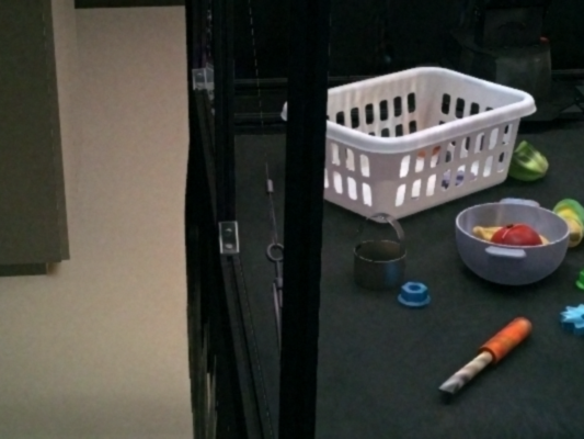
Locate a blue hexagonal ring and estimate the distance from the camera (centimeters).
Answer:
[413, 297], 126.3 centimeters

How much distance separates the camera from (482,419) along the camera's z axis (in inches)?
42.08

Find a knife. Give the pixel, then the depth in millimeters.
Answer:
(507, 336), 1166 millimeters

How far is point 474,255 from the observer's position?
4.243 ft

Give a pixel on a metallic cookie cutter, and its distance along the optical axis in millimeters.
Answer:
[382,274], 1286 millimeters

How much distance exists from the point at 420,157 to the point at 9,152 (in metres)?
1.535

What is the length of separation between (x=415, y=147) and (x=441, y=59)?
62.2 centimetres

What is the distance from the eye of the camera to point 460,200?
5.008 feet

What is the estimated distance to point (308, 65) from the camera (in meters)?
0.676

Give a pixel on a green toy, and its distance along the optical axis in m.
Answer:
(531, 161), 1.569 m

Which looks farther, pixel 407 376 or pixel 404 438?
pixel 407 376

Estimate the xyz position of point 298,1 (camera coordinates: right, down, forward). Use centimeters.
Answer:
(0.3, -11.4, 65.7)

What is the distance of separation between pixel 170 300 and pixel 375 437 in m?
1.958

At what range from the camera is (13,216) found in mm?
3003

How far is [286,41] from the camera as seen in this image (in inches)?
75.25

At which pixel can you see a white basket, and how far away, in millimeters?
(353, 176), 1452 millimeters

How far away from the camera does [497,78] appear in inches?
69.33

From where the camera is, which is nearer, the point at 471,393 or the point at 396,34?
the point at 471,393

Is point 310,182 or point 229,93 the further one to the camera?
point 229,93

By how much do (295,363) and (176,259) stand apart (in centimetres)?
246.3

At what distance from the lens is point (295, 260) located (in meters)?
0.710

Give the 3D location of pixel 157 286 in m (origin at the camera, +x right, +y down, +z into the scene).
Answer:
(-0.326, 0.163, 3.033)

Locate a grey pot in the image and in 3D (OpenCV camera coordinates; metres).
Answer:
(550, 226), at (0.279, 0.008, 1.357)
